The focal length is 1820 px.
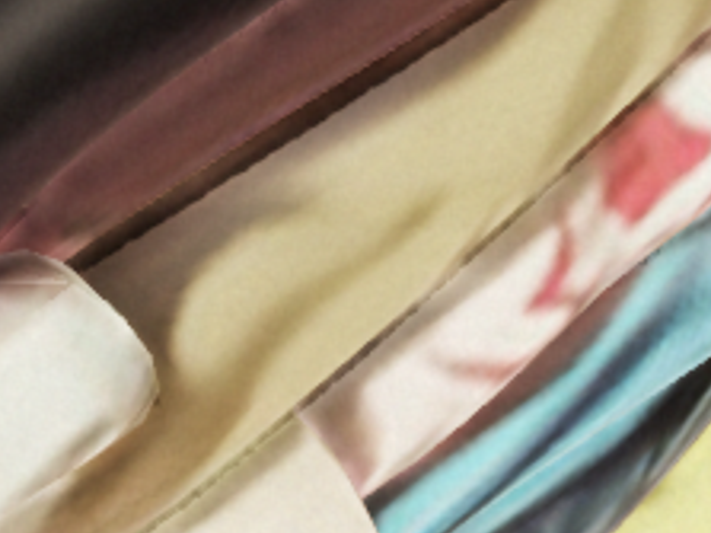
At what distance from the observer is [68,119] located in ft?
0.566

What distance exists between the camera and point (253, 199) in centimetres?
20.2

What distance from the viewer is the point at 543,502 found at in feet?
0.862

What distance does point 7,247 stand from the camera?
0.588 ft

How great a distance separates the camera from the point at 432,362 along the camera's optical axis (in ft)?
0.757

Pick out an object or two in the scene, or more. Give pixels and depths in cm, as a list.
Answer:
- folded maroon garment [365, 11]: 18.7 cm

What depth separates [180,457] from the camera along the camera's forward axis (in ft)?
0.657

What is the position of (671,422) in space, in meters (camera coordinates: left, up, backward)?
(-0.048, -0.024, -0.275)

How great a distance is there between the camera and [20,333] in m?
0.176

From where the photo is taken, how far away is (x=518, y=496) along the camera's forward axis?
26.1 cm

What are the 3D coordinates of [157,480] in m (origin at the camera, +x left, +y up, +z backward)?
(0.021, -0.023, -0.199)
